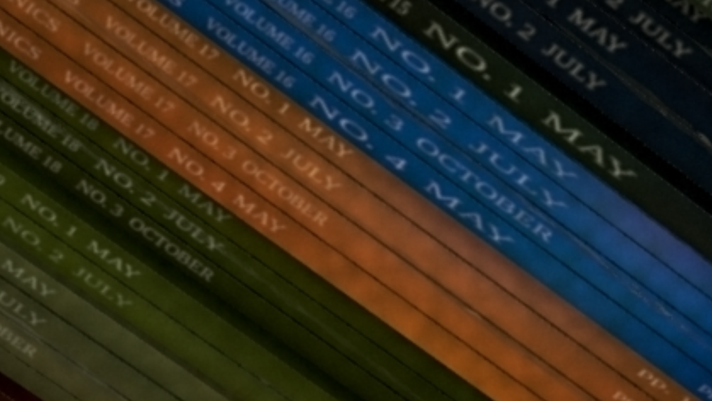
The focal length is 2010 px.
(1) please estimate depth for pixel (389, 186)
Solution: 387 millimeters
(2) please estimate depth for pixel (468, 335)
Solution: 402 millimeters
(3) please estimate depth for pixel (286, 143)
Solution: 385 millimeters
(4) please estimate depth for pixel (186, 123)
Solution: 384 millimeters
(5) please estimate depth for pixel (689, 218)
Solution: 385 millimeters
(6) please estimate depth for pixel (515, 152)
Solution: 382 millimeters
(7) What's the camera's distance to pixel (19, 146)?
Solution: 394 millimeters
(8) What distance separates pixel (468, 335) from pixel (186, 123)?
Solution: 71 millimeters
